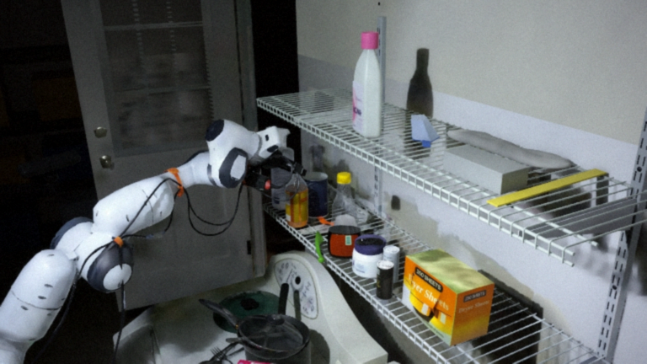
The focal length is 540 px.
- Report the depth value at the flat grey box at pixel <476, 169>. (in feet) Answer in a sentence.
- The depth of the flat grey box at pixel <476, 169> is 3.4 ft.
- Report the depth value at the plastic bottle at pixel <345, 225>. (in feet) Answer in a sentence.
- The depth of the plastic bottle at pixel <345, 225> is 4.9 ft.
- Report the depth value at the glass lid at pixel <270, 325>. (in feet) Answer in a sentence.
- The depth of the glass lid at pixel <270, 325> is 4.8 ft.
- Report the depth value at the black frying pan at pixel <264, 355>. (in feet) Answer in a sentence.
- The depth of the black frying pan at pixel <264, 355> is 4.6 ft.
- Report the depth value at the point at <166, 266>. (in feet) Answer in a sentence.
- The depth of the point at <166, 266> is 10.1 ft.
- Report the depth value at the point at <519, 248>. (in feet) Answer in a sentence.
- The depth of the point at <519, 248> is 4.3 ft.
